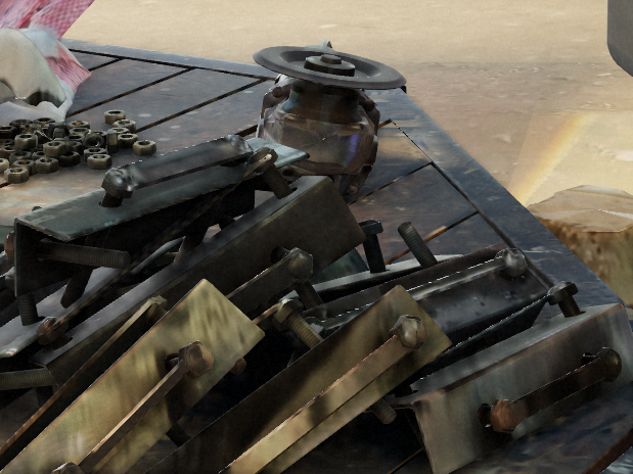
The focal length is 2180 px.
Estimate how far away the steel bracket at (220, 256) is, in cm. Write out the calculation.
Physical size ≈ 14.8 cm
Edge pixels: (51, 374), (332, 180)
Apparent size = sqrt((332 - 51)^2 + (374 - 180)^2) = 341 px
Depth = focal length * physical size / apparent size = 2180 * 14.8 / 341 = 94.6 cm
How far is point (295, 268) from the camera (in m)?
0.91
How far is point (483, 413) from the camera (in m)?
0.90
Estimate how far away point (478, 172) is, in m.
1.28
